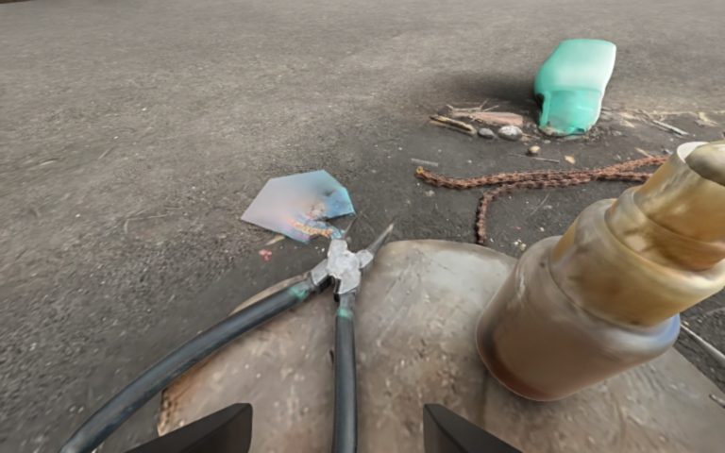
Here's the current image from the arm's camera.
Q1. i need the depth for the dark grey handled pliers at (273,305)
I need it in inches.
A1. 4.9 in.

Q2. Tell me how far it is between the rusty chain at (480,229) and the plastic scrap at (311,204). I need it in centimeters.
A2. 16.1 cm.

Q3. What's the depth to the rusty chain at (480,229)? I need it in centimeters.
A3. 26.0 cm.

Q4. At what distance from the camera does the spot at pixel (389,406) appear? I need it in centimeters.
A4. 10.7 cm.

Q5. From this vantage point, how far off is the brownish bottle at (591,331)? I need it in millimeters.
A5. 70 mm.

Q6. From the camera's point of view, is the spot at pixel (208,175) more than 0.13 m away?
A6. Yes.

